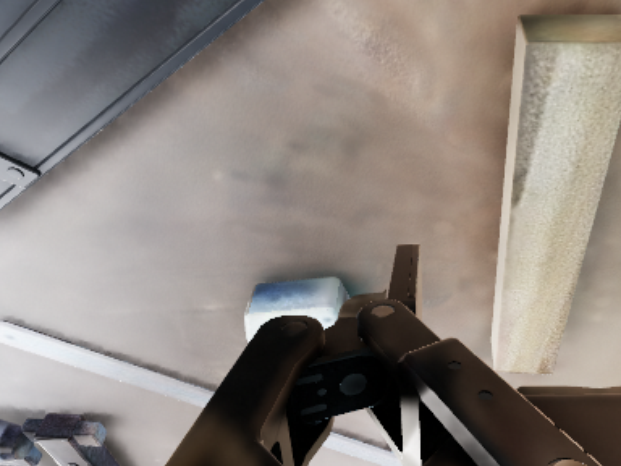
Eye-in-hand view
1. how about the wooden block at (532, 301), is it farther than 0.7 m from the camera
No.
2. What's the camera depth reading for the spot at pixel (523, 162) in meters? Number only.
0.225
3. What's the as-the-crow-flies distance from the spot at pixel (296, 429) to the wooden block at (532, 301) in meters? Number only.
0.214
